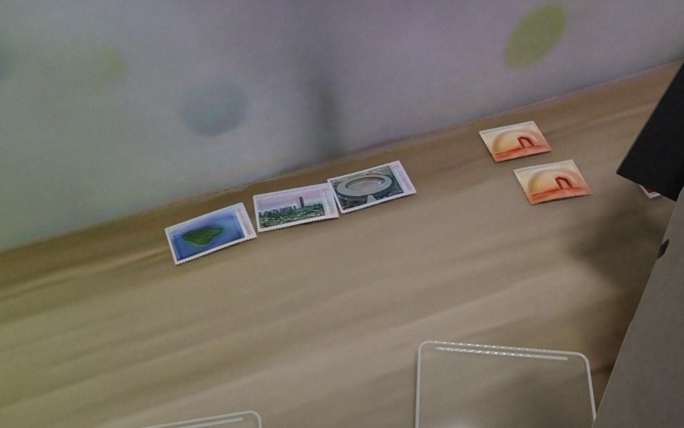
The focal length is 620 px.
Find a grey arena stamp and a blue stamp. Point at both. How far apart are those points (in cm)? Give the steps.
Grey arena stamp: at (367, 193), depth ≈ 39.3 cm
Blue stamp: at (182, 242), depth ≈ 37.4 cm
Gap in the image plane ≈ 11.8 cm
Depth gap = 39.3 - 37.4 = 1.9 cm
Total distance = √(gap in the image plane² + depth gap²) = √(11.8² + 1.9²) = 12.0 cm
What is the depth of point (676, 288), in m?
0.152
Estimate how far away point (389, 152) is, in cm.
41.7
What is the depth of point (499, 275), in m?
0.353
